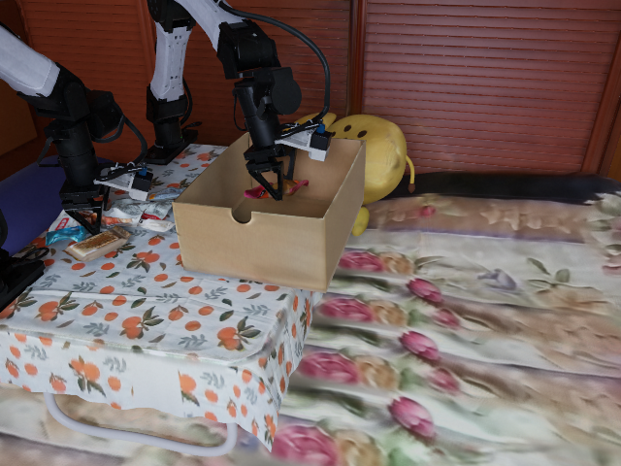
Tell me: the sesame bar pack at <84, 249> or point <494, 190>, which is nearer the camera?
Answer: the sesame bar pack at <84, 249>
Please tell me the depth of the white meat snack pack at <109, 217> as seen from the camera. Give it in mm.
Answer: 948 mm
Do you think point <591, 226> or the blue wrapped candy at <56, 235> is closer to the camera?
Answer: the blue wrapped candy at <56, 235>
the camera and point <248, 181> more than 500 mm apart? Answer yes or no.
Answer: yes
